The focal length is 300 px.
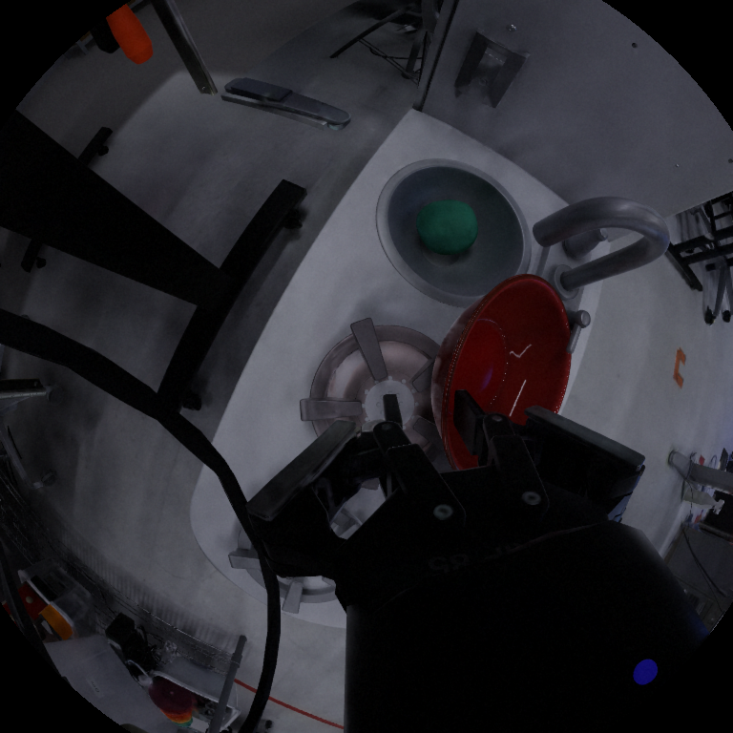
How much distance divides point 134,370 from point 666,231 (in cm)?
98.1

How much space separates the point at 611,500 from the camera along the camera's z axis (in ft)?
0.234

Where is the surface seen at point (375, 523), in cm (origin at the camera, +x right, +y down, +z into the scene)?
(0.2, 4.3, 7.5)

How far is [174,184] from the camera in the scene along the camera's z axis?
2.094 ft

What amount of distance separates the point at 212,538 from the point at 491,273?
0.408 m

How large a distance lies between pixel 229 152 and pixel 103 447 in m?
0.949

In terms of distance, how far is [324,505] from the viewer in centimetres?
10.1

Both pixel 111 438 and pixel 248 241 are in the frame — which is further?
pixel 111 438

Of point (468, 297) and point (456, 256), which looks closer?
point (468, 297)

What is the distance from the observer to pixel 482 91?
0.189 m

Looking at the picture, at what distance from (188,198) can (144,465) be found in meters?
0.755

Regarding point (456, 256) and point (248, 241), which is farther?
point (248, 241)

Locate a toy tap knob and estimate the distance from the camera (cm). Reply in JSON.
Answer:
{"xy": [583, 322], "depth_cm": 19.9}

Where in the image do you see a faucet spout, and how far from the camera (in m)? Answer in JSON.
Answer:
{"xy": [556, 226], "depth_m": 0.147}

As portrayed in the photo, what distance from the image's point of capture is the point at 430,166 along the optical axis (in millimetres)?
254

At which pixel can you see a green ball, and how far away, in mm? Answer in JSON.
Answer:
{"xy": [454, 226], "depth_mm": 262}

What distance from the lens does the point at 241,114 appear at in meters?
0.646

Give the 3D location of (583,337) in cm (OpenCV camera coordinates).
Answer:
(23.9, -3.2, 27.0)

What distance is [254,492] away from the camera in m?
0.247

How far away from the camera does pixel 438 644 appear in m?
0.027
